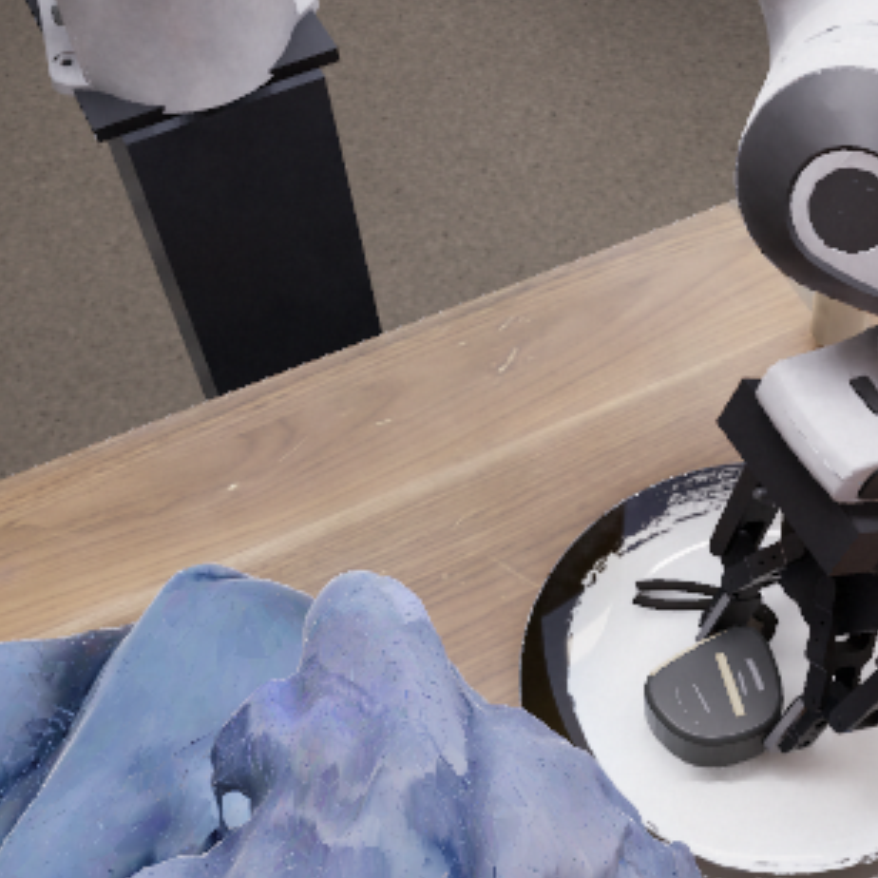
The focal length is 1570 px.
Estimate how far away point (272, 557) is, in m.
0.85
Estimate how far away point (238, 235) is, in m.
1.13
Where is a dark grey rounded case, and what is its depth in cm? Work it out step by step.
Location: (722, 688)
Endpoints: (656, 740), (777, 668)
Apparent span = sqrt((777 - 656)^2 + (740 - 668)^2) = 141 px
Physical span ≈ 7.0 cm
Depth = focal length * physical span / apparent span = 1570 * 7.0 / 141 = 77.9 cm
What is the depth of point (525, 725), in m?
0.62
